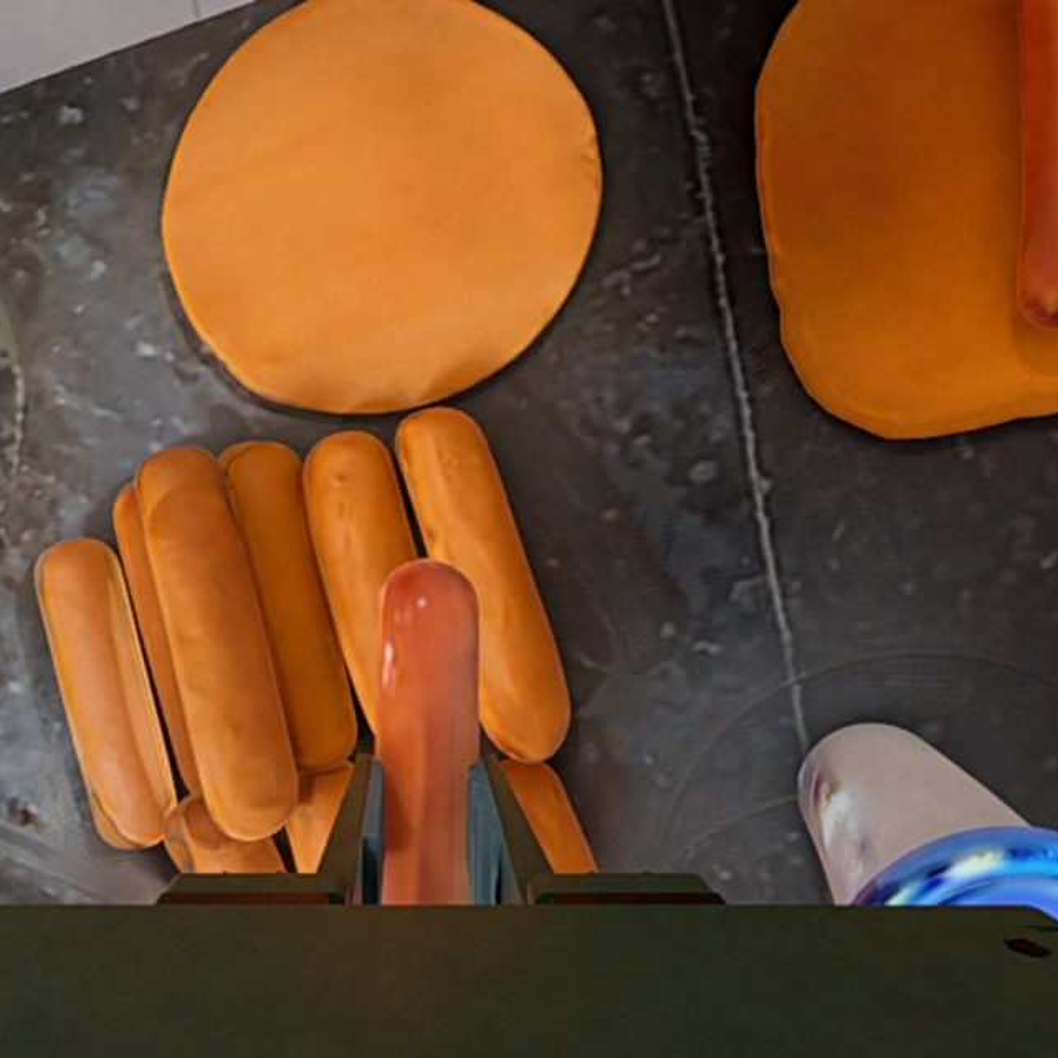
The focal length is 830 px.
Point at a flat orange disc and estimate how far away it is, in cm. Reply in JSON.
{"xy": [313, 265], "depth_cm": 28.1}
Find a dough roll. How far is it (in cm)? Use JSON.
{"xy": [519, 629], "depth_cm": 27.0}
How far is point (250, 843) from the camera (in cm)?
30.5
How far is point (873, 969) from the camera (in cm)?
9.1
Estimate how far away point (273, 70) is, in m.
0.27
